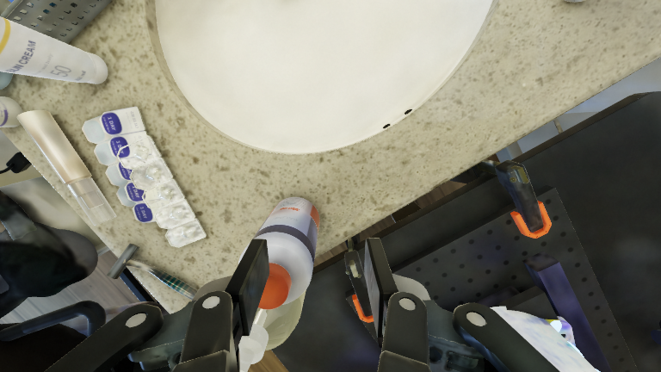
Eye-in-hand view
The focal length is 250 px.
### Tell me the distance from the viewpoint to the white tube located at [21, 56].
Depth: 219 millimetres.

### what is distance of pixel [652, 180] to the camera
About 306 millimetres.

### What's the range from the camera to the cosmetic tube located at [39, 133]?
Maybe 288 millimetres.

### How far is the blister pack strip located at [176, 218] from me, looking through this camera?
That's 327 millimetres.

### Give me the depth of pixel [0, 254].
Maybe 606 millimetres.

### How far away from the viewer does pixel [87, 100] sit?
About 306 millimetres.

